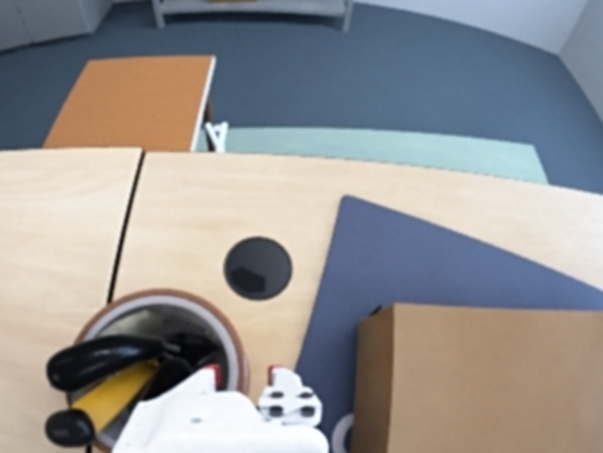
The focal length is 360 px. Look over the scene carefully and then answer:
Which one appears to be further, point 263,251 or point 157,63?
point 157,63

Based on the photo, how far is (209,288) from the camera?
0.271 m

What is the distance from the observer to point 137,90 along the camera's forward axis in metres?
0.757

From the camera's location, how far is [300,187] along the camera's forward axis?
1.075 feet

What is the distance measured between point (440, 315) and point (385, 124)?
133.2 cm

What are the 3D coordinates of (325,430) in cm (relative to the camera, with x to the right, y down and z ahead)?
(2.1, 14.3, 22.9)

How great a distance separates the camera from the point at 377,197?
33.2 centimetres

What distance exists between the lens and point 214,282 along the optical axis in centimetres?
27.4

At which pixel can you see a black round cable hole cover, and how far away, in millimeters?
(246, 265), 285 millimeters

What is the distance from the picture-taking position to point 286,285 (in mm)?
280

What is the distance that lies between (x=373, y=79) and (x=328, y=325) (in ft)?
5.094

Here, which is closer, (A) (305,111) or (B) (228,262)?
(B) (228,262)

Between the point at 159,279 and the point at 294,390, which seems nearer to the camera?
the point at 294,390

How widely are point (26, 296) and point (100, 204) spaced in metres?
0.109

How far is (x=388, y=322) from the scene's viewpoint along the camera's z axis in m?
0.226

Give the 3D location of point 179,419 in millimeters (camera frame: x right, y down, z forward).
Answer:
(-34, 57, 92)

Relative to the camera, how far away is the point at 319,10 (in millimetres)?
1676

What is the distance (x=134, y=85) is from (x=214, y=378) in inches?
31.80
